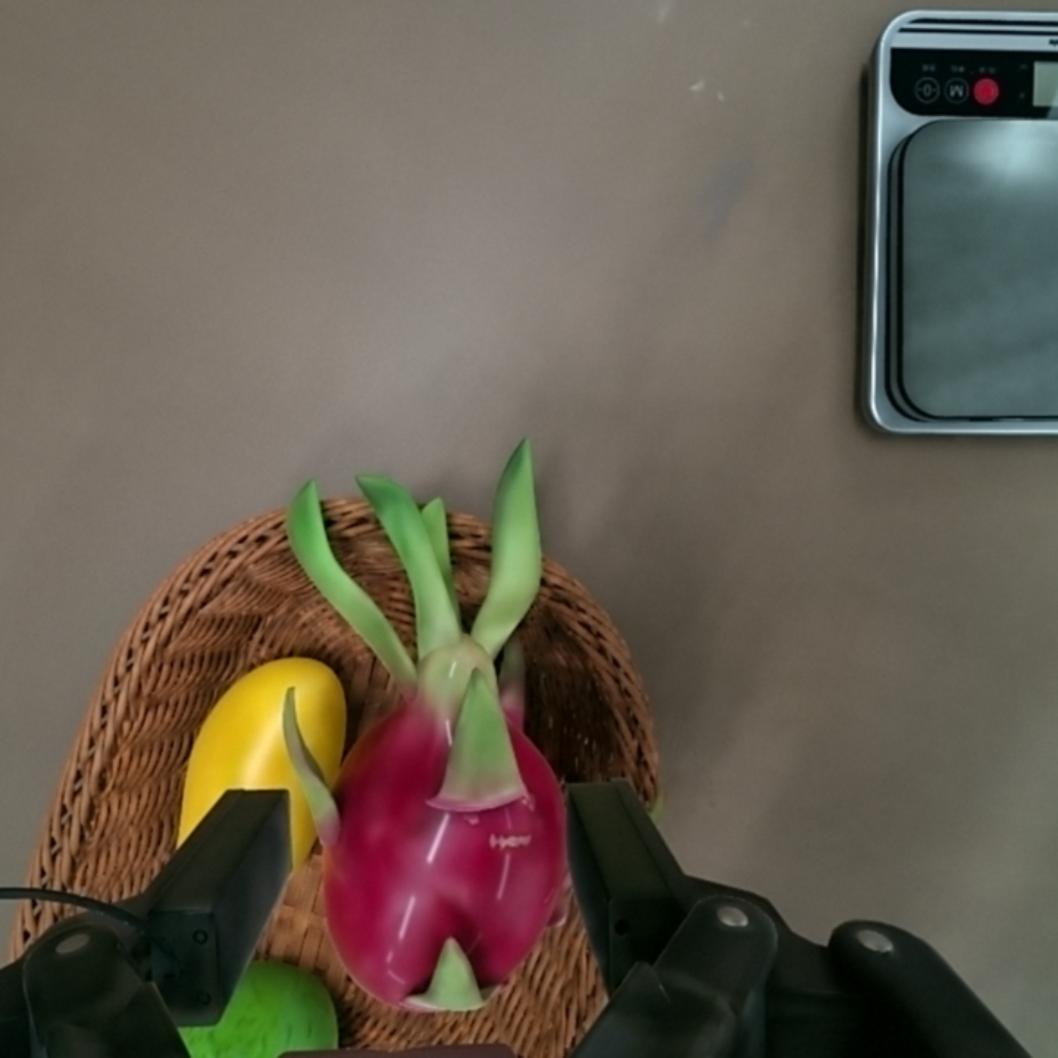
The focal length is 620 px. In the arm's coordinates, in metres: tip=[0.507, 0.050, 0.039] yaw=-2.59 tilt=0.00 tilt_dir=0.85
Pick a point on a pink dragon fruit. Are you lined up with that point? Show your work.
Pink dragon fruit: at (460, 836)
Spot straight below the gripper: (442, 719)
Error right in the image ~ 0.005 m
Error up in the image ~ -0.035 m
Image right, in the arm's axes = (cos(yaw), sin(yaw)) = (cos(-2.59), sin(-2.59)) = (-0.852, -0.524)
Image up, in the arm's axes = (-sin(yaw), cos(yaw)) = (0.524, -0.852)
Move = error right * image right + error up * image up = 0.005 * (-0.852, -0.524) + (-0.035) * (0.524, -0.852) = (-0.023, 0.027) m
Target = tip + move = (0.507, 0.050) + (-0.023, 0.027) = (0.484, 0.077) m
Length of the move = sqrt((-0.023)**2 + 0.027**2) = 0.035 m
Lined up (within 0.02 m)? 0.035 >= 0.02, so no
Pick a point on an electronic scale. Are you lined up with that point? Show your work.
Electronic scale: at (977, 246)
Spot straight below the gripper: (442, 719)
Error right in the image ~ 0.256 m
Error up in the image ~ 0.193 m
Image right, in the arm's axes = (cos(yaw), sin(yaw)) = (cos(-2.59), sin(-2.59)) = (-0.852, -0.524)
Image up, in the arm's axes = (-sin(yaw), cos(yaw)) = (0.524, -0.852)
Move = error right * image right + error up * image up = 0.256 * (-0.852, -0.524) + 0.193 * (0.524, -0.852) = (-0.117, -0.299) m
Target = tip + move = (0.507, 0.050) + (-0.117, -0.299) = (0.390, -0.249) m
Length of the move = sqrt((-0.117)**2 + (-0.299)**2) = 0.321 m
Lined up (within 0.02 m)? 0.321 >= 0.02, so no
